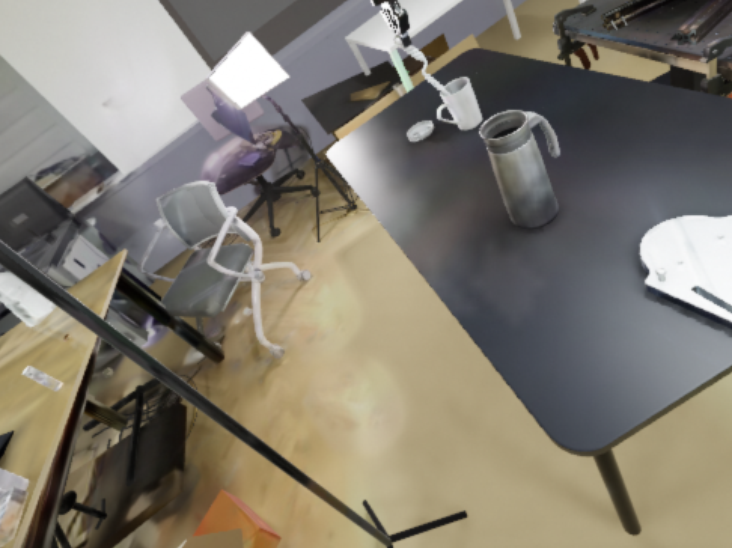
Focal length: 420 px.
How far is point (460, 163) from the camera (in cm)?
112.5
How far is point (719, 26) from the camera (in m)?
0.914
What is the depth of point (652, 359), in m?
0.585
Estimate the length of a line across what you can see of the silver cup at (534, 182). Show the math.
Real size ≈ 24.2 cm
Edge pixels: (509, 110), (549, 224)
Apparent size = sqrt((549 - 509)^2 + (224 - 110)^2) = 121 px
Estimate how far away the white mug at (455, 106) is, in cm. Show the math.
Real size ≈ 14.0 cm
Edge pixels: (448, 83), (463, 129)
Apparent size = sqrt((463 - 448)^2 + (129 - 83)^2) = 48 px
Distance = focal length * real size / apparent size = 420 * 14.0 / 48 = 122.5 cm
